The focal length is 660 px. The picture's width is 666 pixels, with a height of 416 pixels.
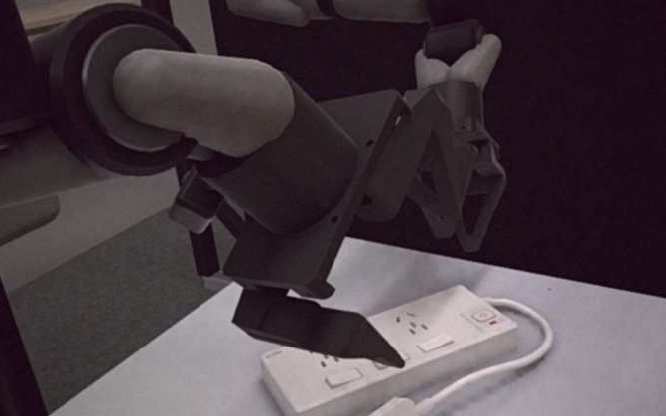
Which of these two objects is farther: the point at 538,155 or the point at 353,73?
the point at 353,73

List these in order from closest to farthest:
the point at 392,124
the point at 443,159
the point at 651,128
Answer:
the point at 392,124 < the point at 443,159 < the point at 651,128

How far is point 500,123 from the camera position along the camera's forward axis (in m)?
1.731

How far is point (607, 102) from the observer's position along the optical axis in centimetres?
157.2

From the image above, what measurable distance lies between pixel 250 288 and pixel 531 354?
335 mm

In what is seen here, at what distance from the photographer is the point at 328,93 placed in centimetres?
195.1

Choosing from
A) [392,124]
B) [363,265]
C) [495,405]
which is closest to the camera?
[392,124]

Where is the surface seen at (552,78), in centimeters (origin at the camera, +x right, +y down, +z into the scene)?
(53.1, -31.2, 161.6)

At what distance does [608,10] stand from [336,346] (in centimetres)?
145.0

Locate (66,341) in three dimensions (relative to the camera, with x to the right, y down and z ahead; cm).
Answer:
(-74.0, 36.9, 181.5)

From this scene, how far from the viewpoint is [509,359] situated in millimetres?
575

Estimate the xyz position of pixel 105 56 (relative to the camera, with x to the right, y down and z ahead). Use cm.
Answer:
(-7.2, -4.8, 20.8)

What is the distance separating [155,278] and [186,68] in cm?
197.9

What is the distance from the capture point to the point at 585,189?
5.558 feet

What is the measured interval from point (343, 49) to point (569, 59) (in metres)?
0.598

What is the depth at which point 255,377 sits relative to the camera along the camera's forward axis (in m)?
0.585

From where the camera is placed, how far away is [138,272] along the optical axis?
215.4 cm

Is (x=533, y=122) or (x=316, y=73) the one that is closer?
(x=533, y=122)

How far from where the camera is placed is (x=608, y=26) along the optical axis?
1506 mm

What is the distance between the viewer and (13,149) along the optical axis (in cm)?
20.3

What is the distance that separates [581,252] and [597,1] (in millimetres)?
638

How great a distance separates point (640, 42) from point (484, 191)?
1032 millimetres

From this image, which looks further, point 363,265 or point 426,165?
point 363,265
